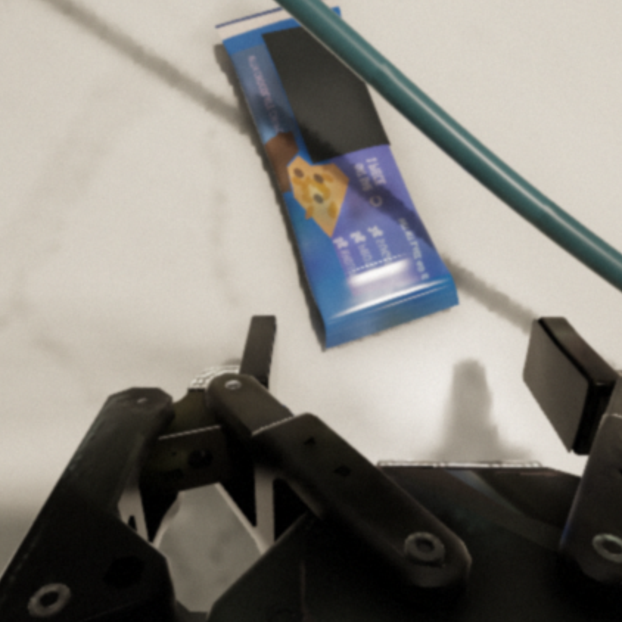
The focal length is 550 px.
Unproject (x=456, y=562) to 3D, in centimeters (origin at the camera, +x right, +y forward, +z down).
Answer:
(1.9, 7.1, 3.3)

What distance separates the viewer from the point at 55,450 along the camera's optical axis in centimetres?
18.8

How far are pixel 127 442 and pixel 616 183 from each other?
0.208 metres

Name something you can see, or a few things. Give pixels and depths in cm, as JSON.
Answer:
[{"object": "blue packet", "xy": [335, 115], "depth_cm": 21.3}]

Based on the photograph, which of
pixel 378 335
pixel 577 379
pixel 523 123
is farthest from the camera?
pixel 523 123

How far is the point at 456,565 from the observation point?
70mm

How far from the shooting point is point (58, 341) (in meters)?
0.199

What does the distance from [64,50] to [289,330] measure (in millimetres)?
153

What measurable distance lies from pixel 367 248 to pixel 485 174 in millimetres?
49

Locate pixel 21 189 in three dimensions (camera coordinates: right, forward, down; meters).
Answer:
(-0.114, 0.217, -0.047)

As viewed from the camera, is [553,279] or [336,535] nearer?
[336,535]

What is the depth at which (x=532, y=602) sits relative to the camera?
0.072 meters

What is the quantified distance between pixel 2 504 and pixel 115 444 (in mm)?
117

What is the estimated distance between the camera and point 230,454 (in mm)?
118

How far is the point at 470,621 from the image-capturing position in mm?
69

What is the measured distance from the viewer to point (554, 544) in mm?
82

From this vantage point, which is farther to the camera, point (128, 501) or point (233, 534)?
point (233, 534)

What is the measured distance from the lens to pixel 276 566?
77mm
